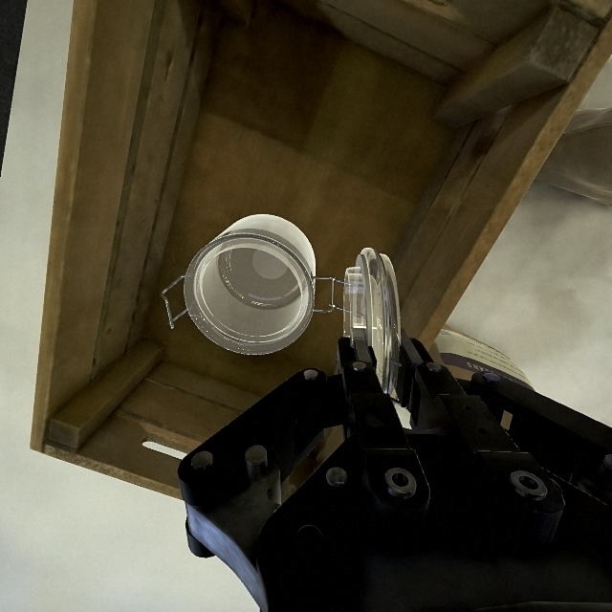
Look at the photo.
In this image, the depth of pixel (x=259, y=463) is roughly 8 cm.
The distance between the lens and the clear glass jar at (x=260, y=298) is 32 cm.
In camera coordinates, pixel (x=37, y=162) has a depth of 29 cm.
